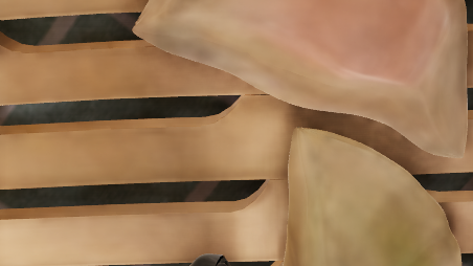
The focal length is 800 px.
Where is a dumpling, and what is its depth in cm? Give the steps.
Pixel: (382, 230)
Edge pixels: (286, 234), (459, 247)
Span in the image = √((459 - 286)² + (247 - 234)²) = 173 px
Physical span ≈ 2.6 cm
Distance = focal length × physical span / span in the image = 800 × 2.6 / 173 = 12.0 cm
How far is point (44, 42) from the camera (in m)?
0.145
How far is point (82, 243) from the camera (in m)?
0.129
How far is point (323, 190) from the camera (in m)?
0.112
